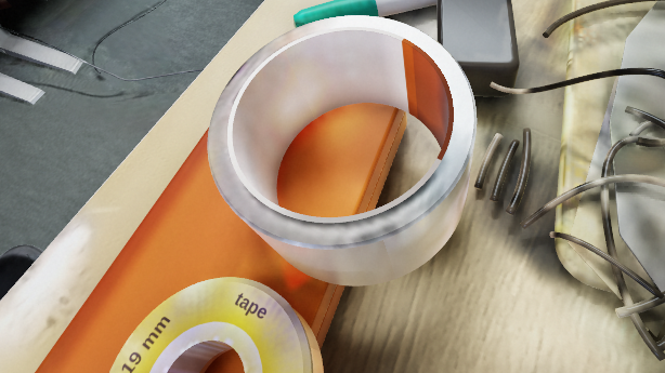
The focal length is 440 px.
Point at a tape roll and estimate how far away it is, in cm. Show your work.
Location: (315, 55)
Endpoints: (259, 49), (448, 238)
Size in pixels = √((448 − 259)² + (238 − 49)²) = 267 px
Physical size ≈ 10.1 cm
Depth = focal length × physical size ÷ size in pixels = 440 × 10.1 ÷ 267 = 16.6 cm
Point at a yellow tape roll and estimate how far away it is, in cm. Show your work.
Location: (168, 343)
Endpoints: (113, 362), (322, 362)
Size in pixels = 322 − 113 = 209 px
Physical size ≈ 6.5 cm
Depth = focal length × physical size ÷ size in pixels = 440 × 6.5 ÷ 209 = 13.7 cm
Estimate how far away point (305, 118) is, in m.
0.206
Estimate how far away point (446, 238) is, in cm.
16.9
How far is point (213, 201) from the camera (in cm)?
19.5
